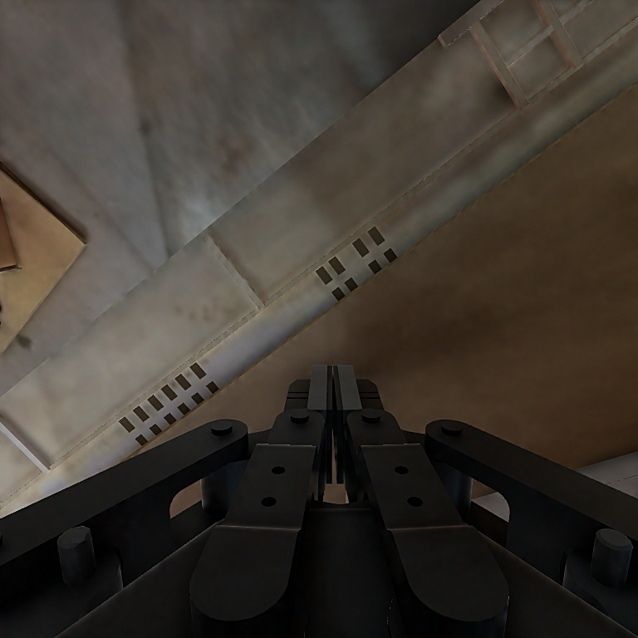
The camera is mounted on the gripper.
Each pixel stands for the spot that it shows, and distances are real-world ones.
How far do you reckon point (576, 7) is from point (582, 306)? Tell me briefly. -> About 0.098 m, straight-line.
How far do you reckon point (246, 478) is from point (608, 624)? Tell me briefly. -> About 0.056 m, straight-line.
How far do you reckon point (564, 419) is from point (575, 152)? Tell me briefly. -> About 0.097 m, straight-line.
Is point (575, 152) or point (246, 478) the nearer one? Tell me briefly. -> Looks like point (246, 478).
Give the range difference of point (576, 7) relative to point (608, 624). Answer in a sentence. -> Point (576, 7) is farther by 0.088 m.
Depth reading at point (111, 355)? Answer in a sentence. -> It's about 0.183 m away.
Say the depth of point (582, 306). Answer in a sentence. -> It's about 0.166 m away.
